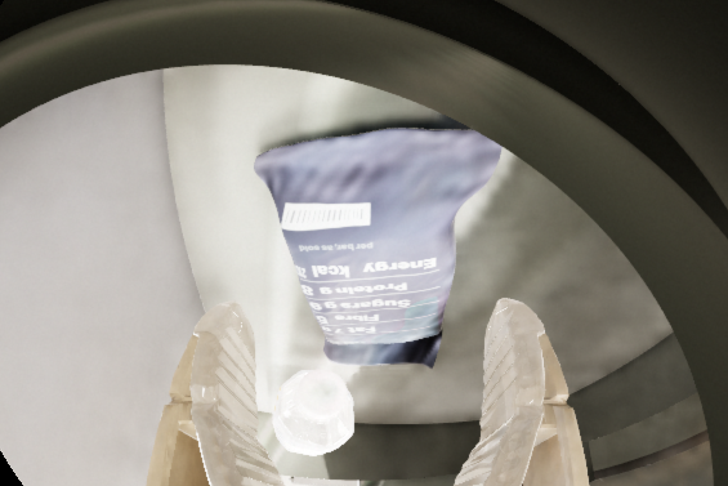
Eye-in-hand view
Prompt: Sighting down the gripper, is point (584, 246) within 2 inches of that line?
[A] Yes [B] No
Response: B

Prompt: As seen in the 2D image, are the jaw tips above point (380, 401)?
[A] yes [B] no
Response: A

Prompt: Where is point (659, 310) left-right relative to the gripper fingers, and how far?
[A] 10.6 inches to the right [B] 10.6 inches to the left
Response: A

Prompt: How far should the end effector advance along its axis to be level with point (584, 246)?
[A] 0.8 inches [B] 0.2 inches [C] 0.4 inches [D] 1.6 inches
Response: A

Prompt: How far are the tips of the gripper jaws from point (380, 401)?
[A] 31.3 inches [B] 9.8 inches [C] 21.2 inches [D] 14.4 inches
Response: B

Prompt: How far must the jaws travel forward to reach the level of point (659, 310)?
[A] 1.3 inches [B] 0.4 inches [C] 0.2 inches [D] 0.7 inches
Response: A

